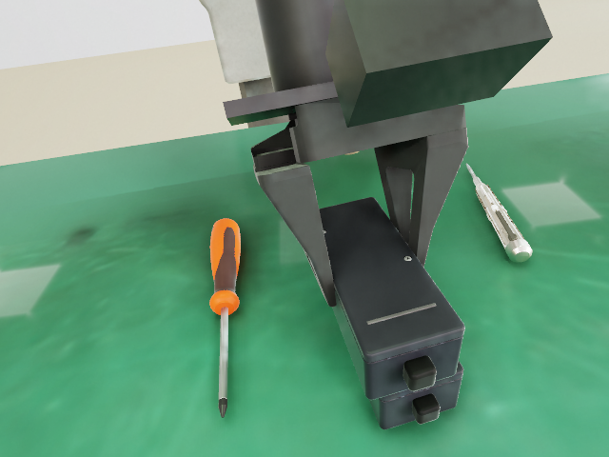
The nearer to the camera, of the small dark box at [440, 365] and the orange screwdriver at [226, 268], is the small dark box.
Point [599, 98] lies at roughly 474 millimetres from the camera.
Along the camera's viewing axis, point [178, 437] is 209 millimetres out.
The range from the camera to point [428, 52] is 80 millimetres.
